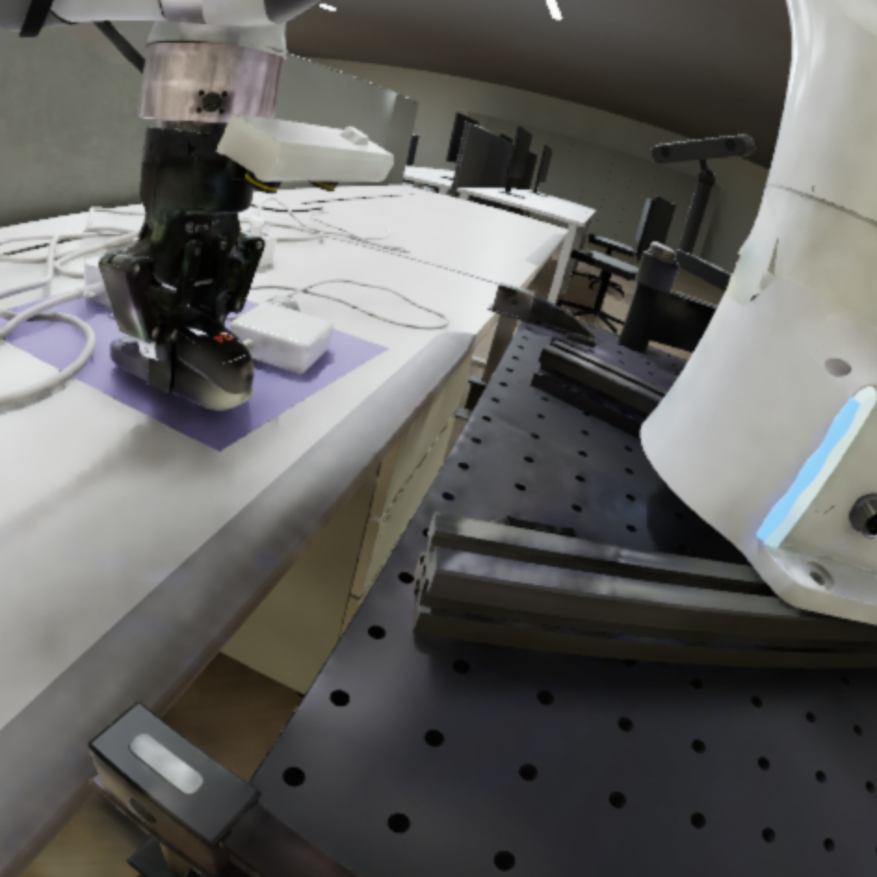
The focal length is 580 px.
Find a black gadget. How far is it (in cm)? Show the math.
Position in the image: (222, 379)
Edges: (211, 408), (218, 321)
Apparent span = √((218 − 211)² + (408 − 321)²) = 87 px
Actual span ≈ 5.9 cm
Depth = focal length × actual span / apparent span = 580 × 5.9 / 87 = 39.3 cm
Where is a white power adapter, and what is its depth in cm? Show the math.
Position in the image: (275, 337)
Edges: (247, 312), (319, 356)
Apparent span = √((319 − 247)² + (356 − 312)²) = 84 px
Actual span ≈ 7.4 cm
Depth = focal length × actual span / apparent span = 580 × 7.4 / 84 = 51.1 cm
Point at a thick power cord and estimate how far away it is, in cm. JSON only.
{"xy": [69, 255], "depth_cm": 66.3}
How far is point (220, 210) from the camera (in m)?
0.324
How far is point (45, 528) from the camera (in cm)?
26.6
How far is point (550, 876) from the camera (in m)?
0.114
